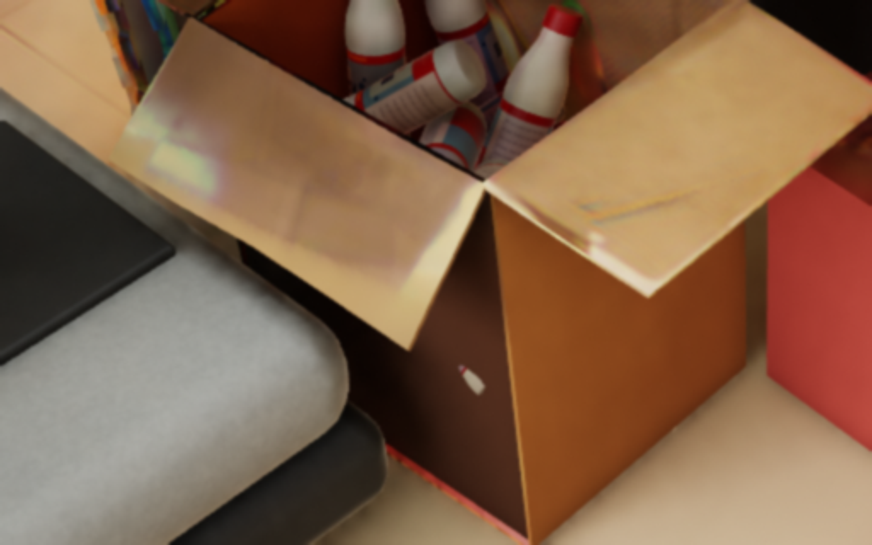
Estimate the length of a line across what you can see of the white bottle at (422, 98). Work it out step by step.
True size ≈ 3.9 cm
Edge pixels: (405, 66), (434, 119)
Size in pixels = √((434 - 405)² + (119 - 66)²) = 60 px
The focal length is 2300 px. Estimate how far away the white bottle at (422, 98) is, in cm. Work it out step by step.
Distance = focal length · true size / size in pixels = 2300 · 3.9 / 60 = 149.5 cm
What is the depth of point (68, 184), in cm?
151.5
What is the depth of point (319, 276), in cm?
133.8
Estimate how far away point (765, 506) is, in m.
1.517
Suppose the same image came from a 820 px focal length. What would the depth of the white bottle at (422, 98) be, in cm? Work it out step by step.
Distance = focal length · true size / size in pixels = 820 · 3.9 / 60 = 53.3 cm
